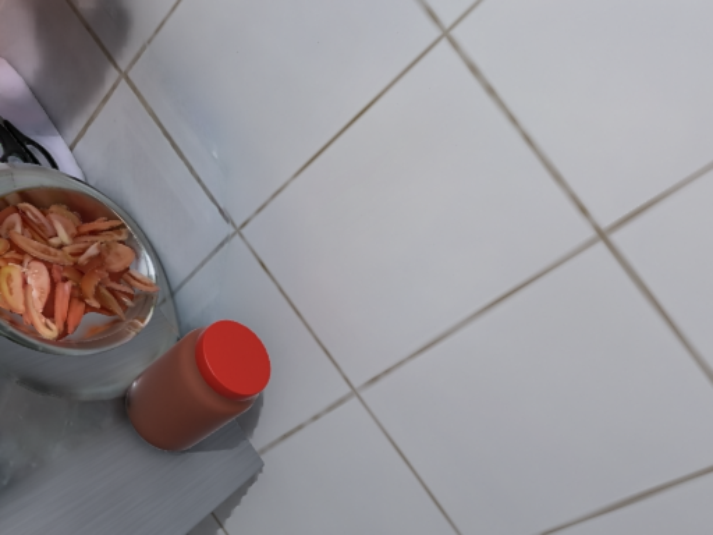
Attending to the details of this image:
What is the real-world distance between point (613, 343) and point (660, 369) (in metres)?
0.05

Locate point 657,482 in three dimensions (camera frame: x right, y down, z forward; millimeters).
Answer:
(313, 223, 656)

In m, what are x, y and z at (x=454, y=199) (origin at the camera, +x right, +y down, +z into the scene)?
(0.104, -0.072, 0.673)

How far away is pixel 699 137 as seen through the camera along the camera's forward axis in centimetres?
56.0

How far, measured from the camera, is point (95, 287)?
0.77 meters

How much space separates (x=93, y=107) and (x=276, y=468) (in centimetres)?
55.6

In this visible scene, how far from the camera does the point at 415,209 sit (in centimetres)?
69.5

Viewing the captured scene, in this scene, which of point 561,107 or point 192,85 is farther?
point 192,85

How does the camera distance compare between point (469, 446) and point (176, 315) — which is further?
point (176, 315)

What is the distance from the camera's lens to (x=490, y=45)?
61.7cm

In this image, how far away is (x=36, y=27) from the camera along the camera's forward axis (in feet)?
2.85

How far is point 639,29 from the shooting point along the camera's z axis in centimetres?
55.9

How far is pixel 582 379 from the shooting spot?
663 millimetres

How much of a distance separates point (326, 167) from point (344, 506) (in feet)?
1.48

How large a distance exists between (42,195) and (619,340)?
2.338 feet

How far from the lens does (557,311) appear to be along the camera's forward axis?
65.6cm

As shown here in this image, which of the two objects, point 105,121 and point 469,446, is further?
point 105,121
